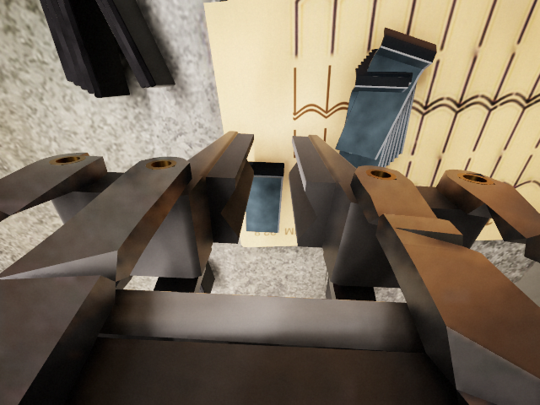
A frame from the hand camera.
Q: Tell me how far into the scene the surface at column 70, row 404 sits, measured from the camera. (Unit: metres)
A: 0.015
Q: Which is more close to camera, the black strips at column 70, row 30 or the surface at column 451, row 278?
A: surface at column 451, row 278
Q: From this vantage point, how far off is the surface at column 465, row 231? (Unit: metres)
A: 0.045
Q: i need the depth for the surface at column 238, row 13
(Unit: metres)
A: 0.095
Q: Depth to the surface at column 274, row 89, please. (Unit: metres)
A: 0.110
